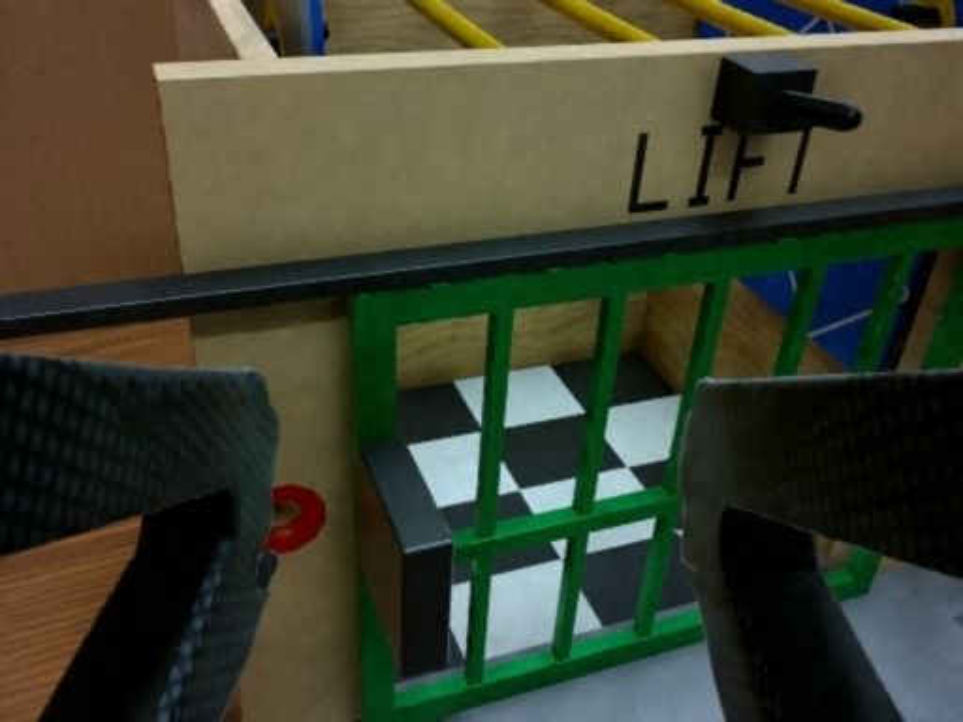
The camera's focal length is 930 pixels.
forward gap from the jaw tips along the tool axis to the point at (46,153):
36.5 cm
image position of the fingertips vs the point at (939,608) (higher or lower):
higher
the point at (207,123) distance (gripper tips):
8.8 cm
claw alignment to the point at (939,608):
right by 14.1 cm / down by 12.9 cm
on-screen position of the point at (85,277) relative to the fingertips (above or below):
above
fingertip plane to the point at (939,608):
16.6 cm
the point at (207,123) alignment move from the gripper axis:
left by 4.3 cm / up by 2.3 cm
